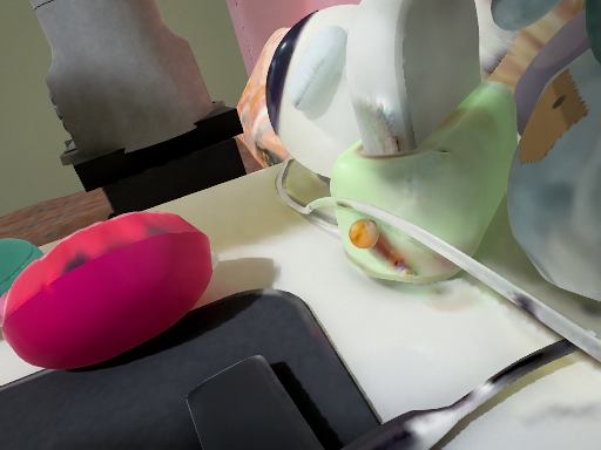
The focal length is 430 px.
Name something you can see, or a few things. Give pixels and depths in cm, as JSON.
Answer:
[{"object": "white cable", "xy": [488, 279], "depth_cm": 9.8}, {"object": "pink-red oval shell", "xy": [48, 314], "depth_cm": 13.0}]

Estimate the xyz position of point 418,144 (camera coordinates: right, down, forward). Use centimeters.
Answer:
(4.1, -2.8, 15.0)

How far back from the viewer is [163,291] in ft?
0.46

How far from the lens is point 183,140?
0.44 metres

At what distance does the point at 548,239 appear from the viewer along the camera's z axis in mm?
116

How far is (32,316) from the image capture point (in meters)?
0.13

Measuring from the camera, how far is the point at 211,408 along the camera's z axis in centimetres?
11.5

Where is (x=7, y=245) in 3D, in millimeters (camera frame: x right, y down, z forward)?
(-151, 11, 224)

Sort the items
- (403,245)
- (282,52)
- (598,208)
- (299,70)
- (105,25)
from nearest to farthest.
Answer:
(598,208) < (403,245) < (299,70) < (282,52) < (105,25)

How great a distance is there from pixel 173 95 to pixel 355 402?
1.270 feet

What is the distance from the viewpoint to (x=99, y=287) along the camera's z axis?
12.9 cm

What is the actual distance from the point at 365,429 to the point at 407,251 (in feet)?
0.20

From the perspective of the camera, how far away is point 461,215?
0.15 meters

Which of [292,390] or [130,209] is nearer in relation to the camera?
[292,390]

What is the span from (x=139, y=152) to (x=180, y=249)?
0.32 meters

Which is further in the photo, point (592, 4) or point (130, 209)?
point (130, 209)

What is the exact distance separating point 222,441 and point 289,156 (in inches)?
9.78

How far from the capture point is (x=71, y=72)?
0.40 metres
